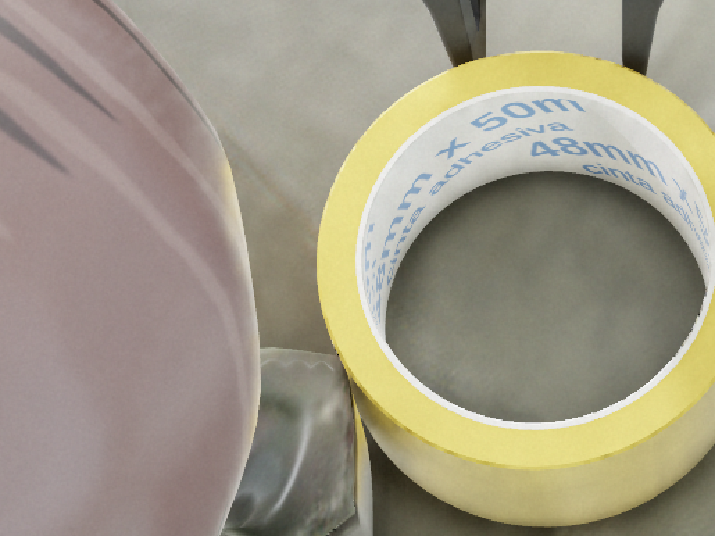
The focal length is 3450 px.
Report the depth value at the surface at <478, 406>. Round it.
81 cm.
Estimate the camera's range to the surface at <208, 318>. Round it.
51 cm.
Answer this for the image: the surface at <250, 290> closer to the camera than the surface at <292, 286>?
Yep.
